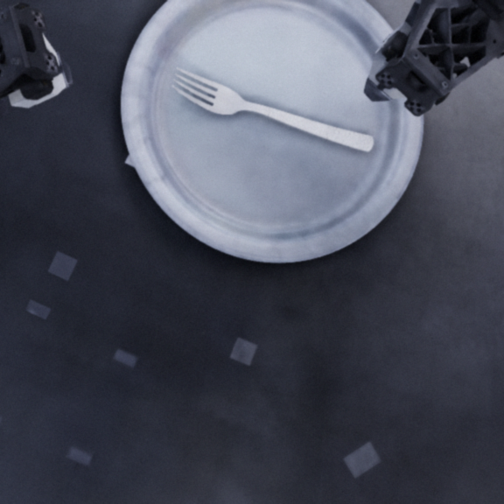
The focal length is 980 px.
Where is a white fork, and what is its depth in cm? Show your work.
Pixel: (226, 102)
Opposite edges: (178, 84), (368, 151)
Size in the image = √((368 - 178)² + (151 - 84)²) = 201 px
True size ≈ 17.7 cm
Depth = focal length · true size / size in the image = 980 · 17.7 / 201 = 86.3 cm
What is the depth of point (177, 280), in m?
0.84
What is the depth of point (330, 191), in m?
0.86
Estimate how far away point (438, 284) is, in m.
0.86
